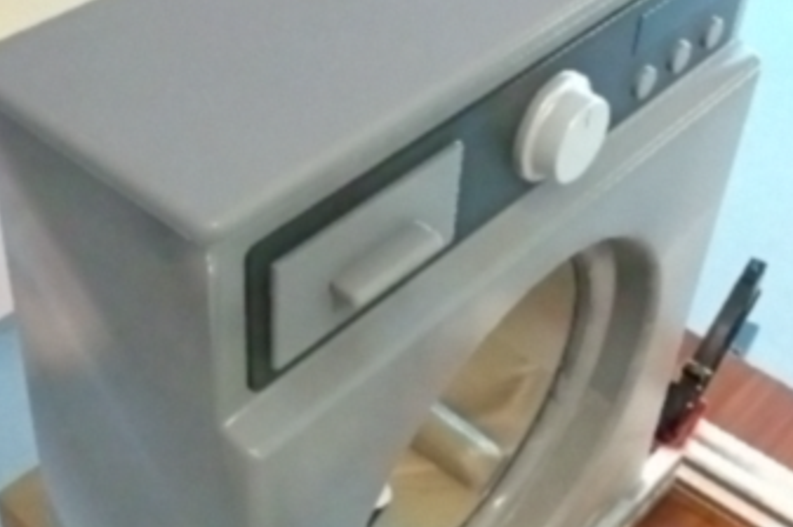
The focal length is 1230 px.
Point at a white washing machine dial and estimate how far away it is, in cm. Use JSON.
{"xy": [549, 128], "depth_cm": 50.4}
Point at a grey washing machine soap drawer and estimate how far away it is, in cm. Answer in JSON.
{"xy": [349, 271], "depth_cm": 44.4}
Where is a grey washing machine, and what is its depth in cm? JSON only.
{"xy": [380, 3], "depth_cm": 49.5}
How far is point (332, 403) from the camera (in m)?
0.463
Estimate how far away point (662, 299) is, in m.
0.712
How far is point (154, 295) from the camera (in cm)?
43.3
